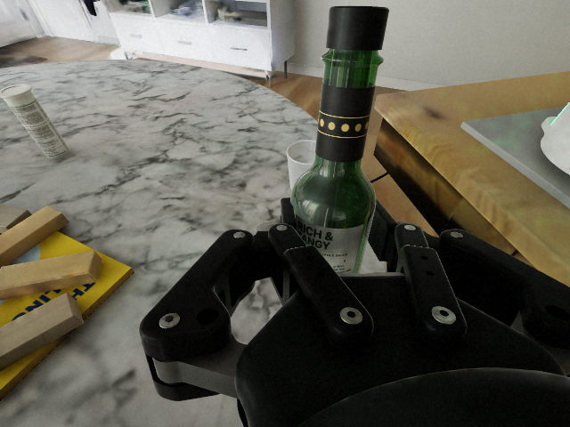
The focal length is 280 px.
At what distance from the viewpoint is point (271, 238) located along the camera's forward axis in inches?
4.71

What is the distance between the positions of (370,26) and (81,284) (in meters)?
0.282

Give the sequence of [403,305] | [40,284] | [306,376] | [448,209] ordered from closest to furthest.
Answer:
[306,376]
[403,305]
[40,284]
[448,209]

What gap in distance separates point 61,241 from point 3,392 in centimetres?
13.1

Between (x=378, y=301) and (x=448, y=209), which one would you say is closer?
(x=378, y=301)

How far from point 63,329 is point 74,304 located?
1.9cm

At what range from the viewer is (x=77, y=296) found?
0.774 feet

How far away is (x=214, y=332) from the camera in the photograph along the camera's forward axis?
7.3 centimetres

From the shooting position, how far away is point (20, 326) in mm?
204

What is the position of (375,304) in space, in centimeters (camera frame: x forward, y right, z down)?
(8.6, 2.8, 2.8)

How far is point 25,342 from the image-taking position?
7.74 inches

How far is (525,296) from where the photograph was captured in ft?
0.301

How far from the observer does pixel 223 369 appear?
0.239 feet

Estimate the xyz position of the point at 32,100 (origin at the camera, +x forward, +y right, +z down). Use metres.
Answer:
(0.341, -0.307, -0.138)

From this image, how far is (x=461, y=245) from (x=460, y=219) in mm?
337

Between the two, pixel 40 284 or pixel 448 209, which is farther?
pixel 448 209

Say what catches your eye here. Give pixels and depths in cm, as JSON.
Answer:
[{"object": "green sauce bottle", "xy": [349, 81], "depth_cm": 11.4}, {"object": "white tube", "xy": [34, 122], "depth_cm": 35.0}, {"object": "wooden block", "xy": [13, 245], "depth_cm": 25.7}]

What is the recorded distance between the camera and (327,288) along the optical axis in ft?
0.271
